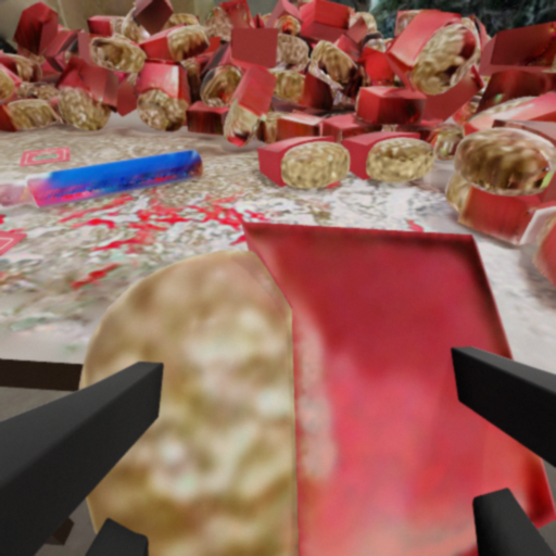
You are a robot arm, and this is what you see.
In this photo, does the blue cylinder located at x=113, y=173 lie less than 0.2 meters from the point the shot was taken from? no
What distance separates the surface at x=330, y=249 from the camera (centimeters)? about 7.0 centimeters
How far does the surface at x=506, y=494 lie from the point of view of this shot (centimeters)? about 6.2 centimeters
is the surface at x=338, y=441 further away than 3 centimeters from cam yes
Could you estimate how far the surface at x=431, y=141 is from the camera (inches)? about 15.5 inches
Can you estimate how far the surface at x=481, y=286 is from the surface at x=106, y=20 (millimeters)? about 939 millimeters
